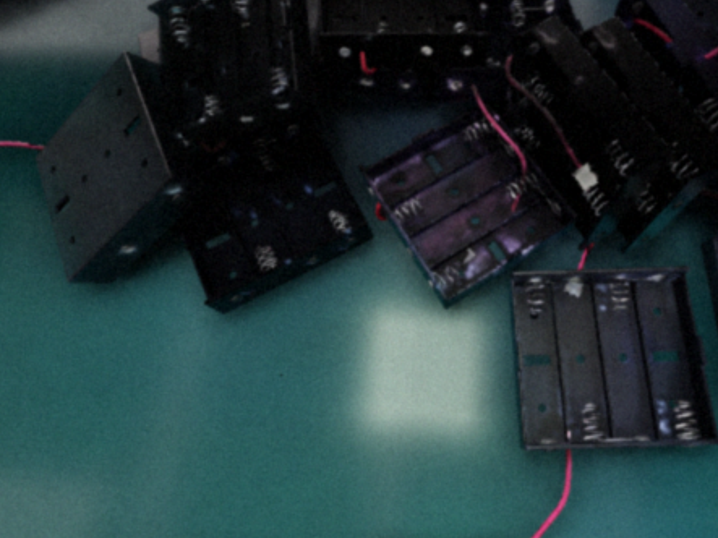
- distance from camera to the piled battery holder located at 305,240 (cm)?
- ~20.9 centimetres
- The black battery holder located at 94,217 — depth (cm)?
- ~20.0 centimetres
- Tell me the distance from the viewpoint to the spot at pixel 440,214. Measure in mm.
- ~202 millimetres
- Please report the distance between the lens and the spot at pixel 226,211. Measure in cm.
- ~21.5 centimetres
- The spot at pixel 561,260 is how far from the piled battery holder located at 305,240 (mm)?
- ~100 millimetres
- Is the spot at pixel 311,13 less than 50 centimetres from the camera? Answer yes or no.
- yes
